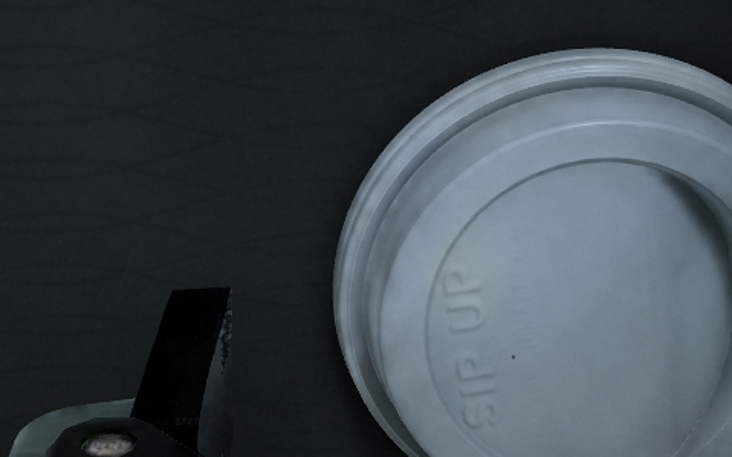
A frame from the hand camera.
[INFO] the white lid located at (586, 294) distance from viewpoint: 21.5 centimetres
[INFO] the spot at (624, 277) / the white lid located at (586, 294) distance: 0.7 centimetres
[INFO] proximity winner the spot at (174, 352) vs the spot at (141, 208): The spot at (174, 352)
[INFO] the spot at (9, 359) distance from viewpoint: 23.3 centimetres
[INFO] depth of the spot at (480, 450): 22.3 centimetres
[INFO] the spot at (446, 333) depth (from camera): 21.6 centimetres
